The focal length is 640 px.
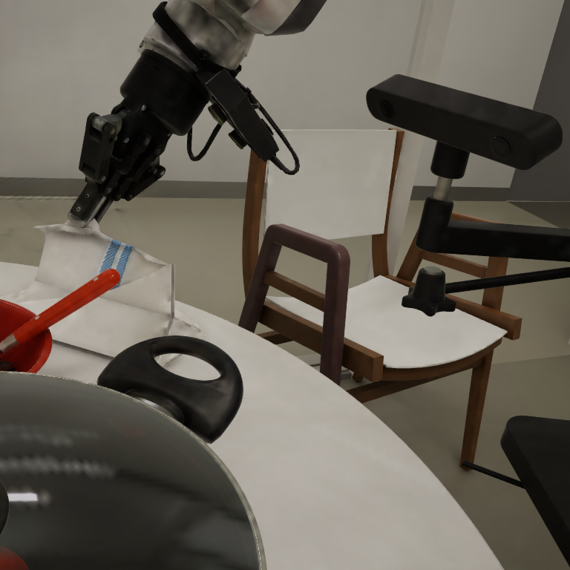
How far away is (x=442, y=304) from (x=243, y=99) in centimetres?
25.7

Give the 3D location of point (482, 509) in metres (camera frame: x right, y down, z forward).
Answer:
(0.477, 0.541, 1.555)

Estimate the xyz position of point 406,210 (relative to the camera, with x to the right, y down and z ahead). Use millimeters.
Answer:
(341, -210, 1814)

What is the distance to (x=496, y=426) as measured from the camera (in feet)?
6.175

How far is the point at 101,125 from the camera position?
55.5 cm

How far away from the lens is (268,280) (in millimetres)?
1413

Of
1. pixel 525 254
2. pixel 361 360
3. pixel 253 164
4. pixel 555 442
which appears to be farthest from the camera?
pixel 253 164

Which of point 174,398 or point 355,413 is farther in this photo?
point 355,413

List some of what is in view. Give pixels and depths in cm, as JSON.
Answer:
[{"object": "red-handled spoon", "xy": [76, 301], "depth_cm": 47.4}, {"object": "wooden chair", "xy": [427, 351], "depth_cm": 136.8}]

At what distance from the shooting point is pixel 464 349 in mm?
1390

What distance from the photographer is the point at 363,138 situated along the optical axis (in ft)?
5.255

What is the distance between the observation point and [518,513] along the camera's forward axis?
1.560 metres

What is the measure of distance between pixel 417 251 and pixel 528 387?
29.13 inches

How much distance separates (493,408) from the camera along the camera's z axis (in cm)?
196.7

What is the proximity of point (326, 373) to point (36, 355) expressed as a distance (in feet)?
2.795

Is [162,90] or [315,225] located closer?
[162,90]

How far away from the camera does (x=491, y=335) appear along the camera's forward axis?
1443 mm
